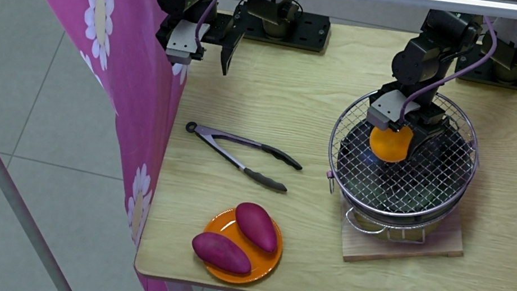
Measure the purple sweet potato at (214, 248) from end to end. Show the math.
Physical span ~ 11.7 cm
Endpoints: (193, 238), (251, 267)
Span in the image = sqrt((251 - 193)**2 + (267 - 238)**2) = 65 px
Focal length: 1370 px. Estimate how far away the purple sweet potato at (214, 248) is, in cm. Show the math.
Distance from the camera = focal length * physical span / span in the image = 1370 * 11.7 / 65 = 246.6 cm
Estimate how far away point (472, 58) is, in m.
2.661
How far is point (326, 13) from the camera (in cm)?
369.6
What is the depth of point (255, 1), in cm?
262.8
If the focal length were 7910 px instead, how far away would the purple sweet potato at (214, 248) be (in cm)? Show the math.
Distance from the camera = focal length * physical span / span in the image = 7910 * 11.7 / 65 = 1423.8 cm
